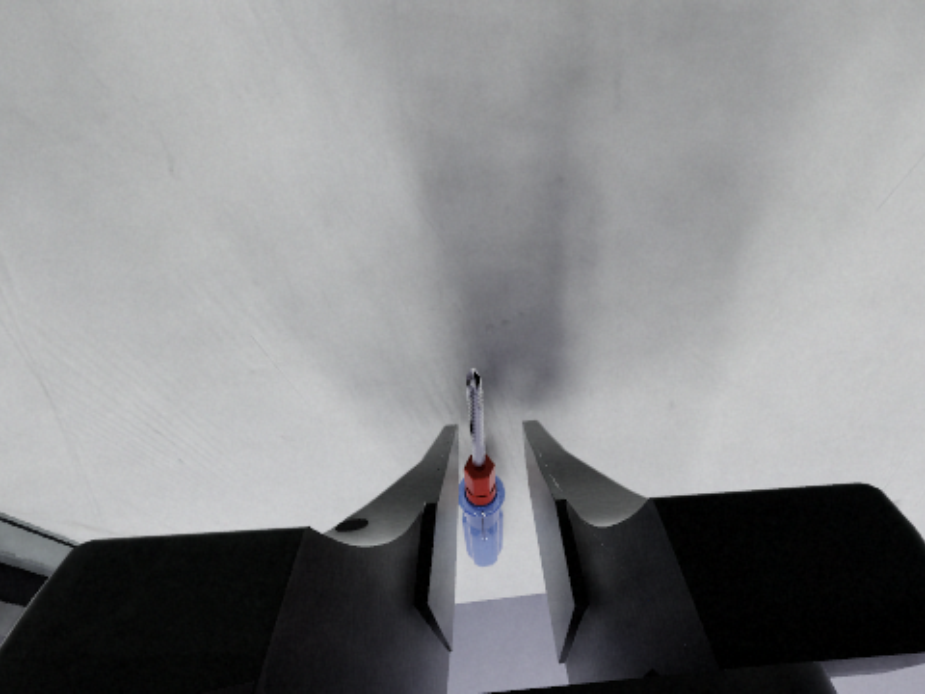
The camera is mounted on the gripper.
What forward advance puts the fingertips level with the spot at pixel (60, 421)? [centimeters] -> 1.2 cm.
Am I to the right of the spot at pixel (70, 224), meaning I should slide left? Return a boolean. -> True
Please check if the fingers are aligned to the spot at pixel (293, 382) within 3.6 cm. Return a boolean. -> False
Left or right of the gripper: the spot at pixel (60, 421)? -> Left.
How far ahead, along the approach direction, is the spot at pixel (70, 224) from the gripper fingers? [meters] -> 0.012 m.
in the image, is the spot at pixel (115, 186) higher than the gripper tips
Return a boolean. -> True.
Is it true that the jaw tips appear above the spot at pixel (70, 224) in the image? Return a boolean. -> False.
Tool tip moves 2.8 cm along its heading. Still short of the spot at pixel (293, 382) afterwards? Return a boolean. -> False
